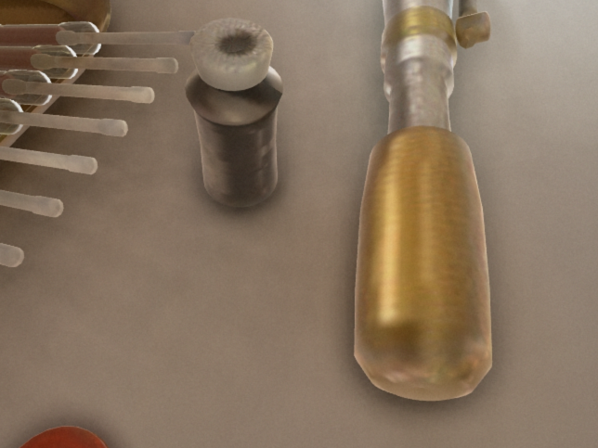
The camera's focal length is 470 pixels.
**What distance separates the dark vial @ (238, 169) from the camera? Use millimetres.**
Approx. 117 millimetres.

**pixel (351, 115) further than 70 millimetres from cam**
Yep.

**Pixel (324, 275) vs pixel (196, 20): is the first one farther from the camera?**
Nope.

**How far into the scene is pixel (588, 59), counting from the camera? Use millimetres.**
Approx. 178 millimetres.

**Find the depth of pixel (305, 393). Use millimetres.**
Approx. 105 millimetres.

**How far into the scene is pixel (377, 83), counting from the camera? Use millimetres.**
Approx. 164 millimetres.

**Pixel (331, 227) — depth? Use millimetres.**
Approx. 130 millimetres.

